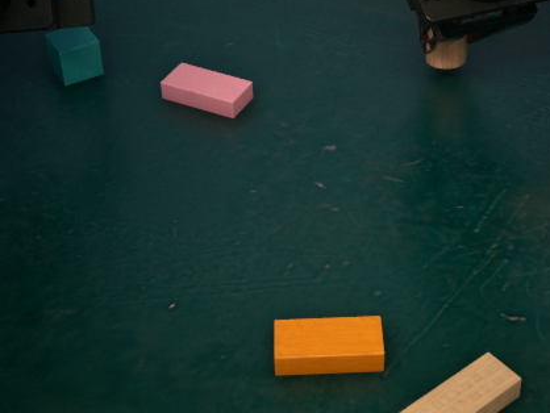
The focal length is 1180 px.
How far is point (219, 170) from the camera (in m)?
0.769
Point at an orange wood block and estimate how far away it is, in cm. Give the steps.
Location: (301, 357)
Endpoints: (273, 348), (383, 343)
Span in the image = √((383 − 273)² + (348 − 343)²) = 110 px
Actual span ≈ 5.8 cm
Depth = focal length × actual span ÷ span in the image = 1180 × 5.8 ÷ 110 = 62.2 cm
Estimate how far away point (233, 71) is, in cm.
86.2
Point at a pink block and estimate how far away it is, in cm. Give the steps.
Location: (213, 88)
Endpoints: (164, 78), (248, 101)
Span in the image = √((248 − 164)² + (101 − 78)²) = 87 px
Actual span ≈ 6.1 cm
Depth = focal length × actual span ÷ span in the image = 1180 × 6.1 ÷ 87 = 82.7 cm
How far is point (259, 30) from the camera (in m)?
0.908
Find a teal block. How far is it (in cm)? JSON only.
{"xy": [80, 57], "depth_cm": 83.9}
